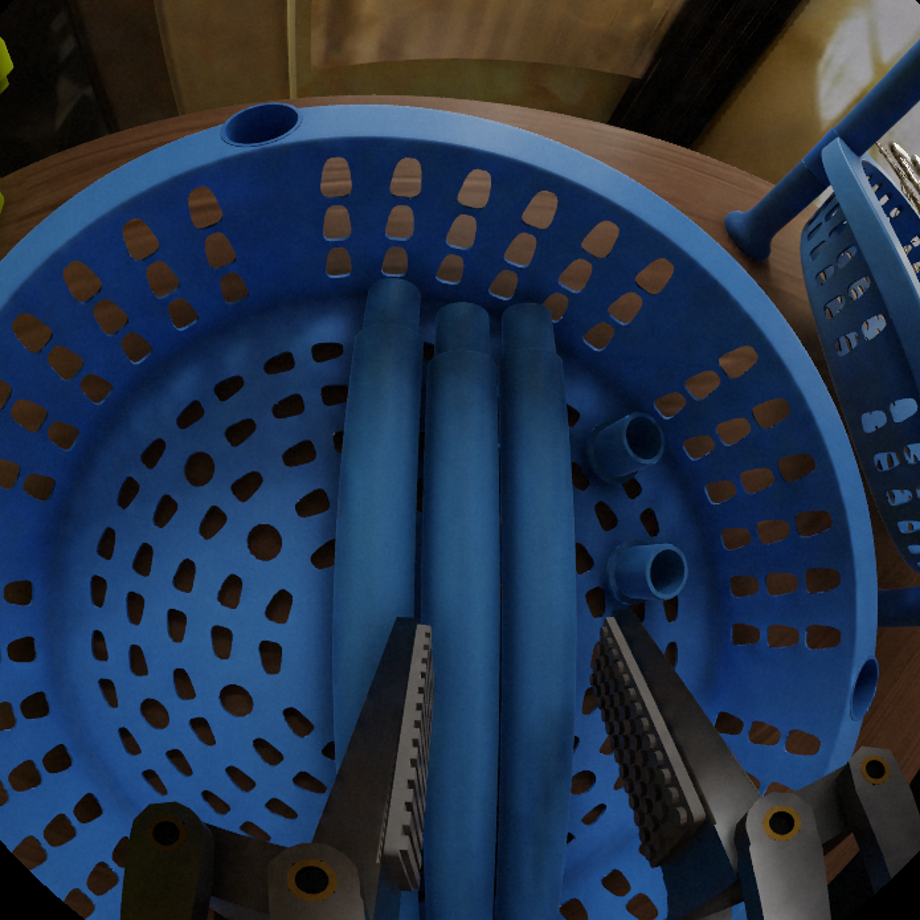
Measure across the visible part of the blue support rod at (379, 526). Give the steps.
Actual size ≈ 2.1 cm
Edges: (336, 525), (415, 527)
Size in the image = √((415 − 336)² + (527 − 525)²) = 79 px
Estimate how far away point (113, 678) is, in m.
0.086
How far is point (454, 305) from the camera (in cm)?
12.8
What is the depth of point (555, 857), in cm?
8.0
